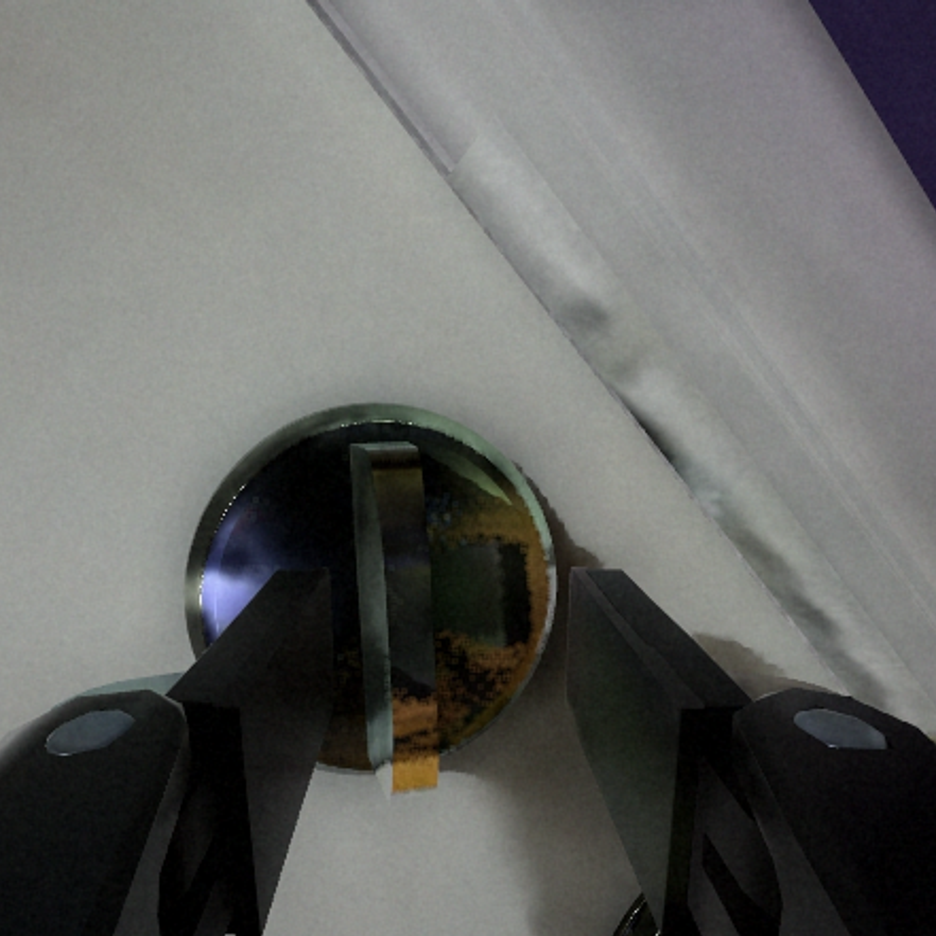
Q1. Which side of the fingers is the surface at (327, 32) on, and how far over? Report lengths in millimetres.
A1. left by 19

Q2. 13 mm forward along the gripper axis — would that still leave it short of the surface at (327, 32)?
A2. yep

Q3. Which way is the surface at (493, 582) from the fingertips, left or right, and how far? Report lengths in millimetres.
A3. right by 8

